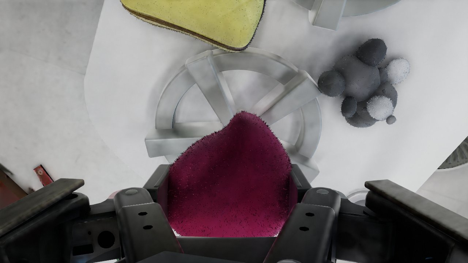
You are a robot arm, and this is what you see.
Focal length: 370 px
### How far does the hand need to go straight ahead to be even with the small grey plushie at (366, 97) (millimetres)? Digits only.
88

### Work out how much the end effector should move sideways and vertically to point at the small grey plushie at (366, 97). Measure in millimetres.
95 to the right, 31 up

